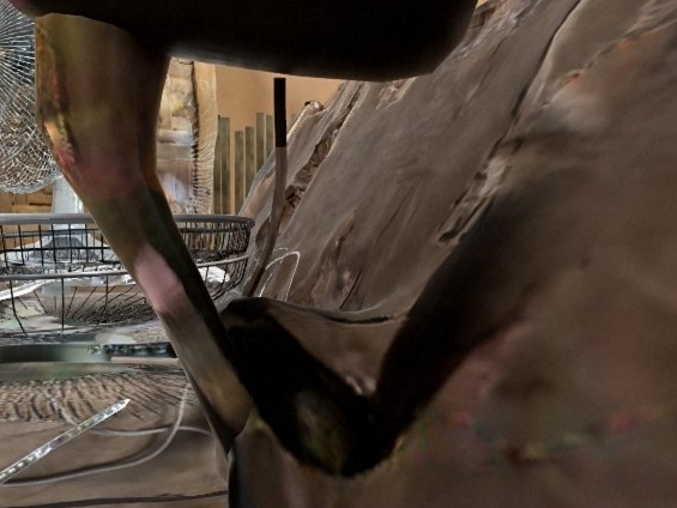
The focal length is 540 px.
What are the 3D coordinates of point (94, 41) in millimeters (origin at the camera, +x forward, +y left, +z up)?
(234, 107, 92)

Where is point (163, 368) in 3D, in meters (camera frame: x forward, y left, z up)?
(0.529, 0.177, -0.116)

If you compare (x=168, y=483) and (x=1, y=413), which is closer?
(x=168, y=483)

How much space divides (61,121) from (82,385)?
30.4 centimetres

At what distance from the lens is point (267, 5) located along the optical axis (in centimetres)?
21.3

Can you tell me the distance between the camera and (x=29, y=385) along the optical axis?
0.459m

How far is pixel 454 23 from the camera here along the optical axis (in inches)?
8.85

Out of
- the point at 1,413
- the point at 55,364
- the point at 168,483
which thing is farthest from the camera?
the point at 55,364

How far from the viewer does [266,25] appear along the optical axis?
0.724 feet

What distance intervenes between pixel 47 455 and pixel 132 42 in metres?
0.273

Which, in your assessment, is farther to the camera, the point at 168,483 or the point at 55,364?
the point at 55,364

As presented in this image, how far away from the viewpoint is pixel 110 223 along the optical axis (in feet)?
0.798

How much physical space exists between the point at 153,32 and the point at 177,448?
0.864 ft

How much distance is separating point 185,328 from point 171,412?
19.6cm

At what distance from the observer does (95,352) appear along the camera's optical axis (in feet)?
1.638

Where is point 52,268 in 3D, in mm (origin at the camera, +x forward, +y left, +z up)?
(586, 320, -18)

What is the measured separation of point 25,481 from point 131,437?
0.243 ft

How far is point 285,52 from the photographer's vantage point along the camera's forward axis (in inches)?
9.18

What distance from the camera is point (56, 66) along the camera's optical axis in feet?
0.780

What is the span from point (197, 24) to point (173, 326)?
5.25 inches

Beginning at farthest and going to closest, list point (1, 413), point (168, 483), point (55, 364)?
point (55, 364)
point (1, 413)
point (168, 483)

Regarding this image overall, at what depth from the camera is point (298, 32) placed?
0.222 m
